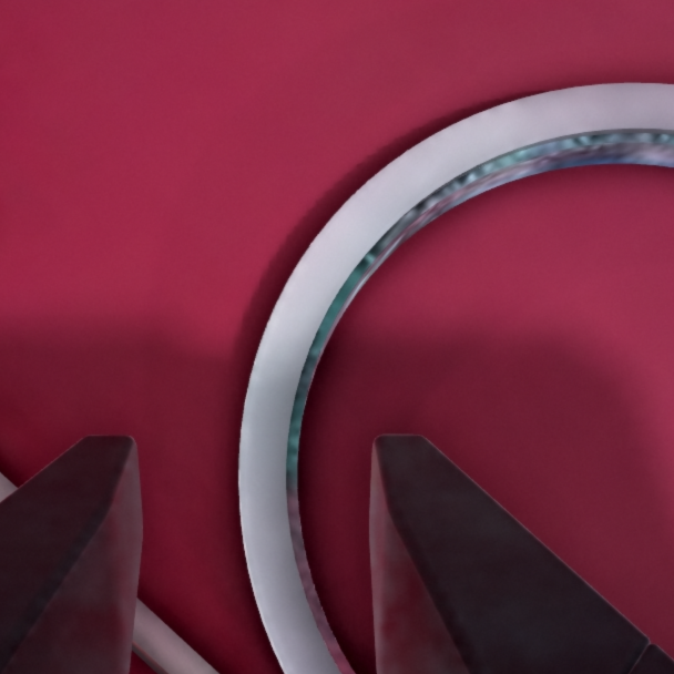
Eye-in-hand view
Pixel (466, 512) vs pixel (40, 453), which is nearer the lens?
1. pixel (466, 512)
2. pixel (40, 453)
1. pixel (466, 512)
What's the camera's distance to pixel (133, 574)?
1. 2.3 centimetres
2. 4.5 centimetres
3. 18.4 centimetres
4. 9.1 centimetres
4. 9.1 centimetres
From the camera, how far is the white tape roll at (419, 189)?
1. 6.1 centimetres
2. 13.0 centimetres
2. 13.0 centimetres
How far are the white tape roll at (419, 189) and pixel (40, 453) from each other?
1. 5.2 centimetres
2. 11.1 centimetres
1. 5.2 centimetres
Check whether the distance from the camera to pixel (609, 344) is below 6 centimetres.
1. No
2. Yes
1. No
